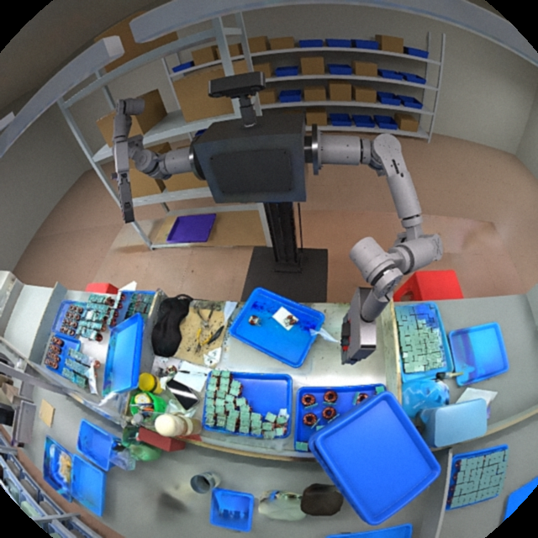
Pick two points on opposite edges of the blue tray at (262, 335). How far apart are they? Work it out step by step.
Actual span ~ 24.7 cm
Edges: (262, 352), (289, 299)
Span in the image = sqrt((289 - 262)**2 + (352 - 299)**2) = 59 px
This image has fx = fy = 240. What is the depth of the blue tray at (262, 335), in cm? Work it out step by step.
Distance from the camera = focal length * actual span / span in the image = 240 * 24.7 / 59 = 100.5 cm
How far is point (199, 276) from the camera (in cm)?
209.8
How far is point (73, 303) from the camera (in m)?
1.19
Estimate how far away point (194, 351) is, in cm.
94.1
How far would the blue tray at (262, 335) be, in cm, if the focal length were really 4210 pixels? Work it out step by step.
Distance from the camera = focal length * actual span / span in the image = 4210 * 24.7 / 59 = 1762.5 cm
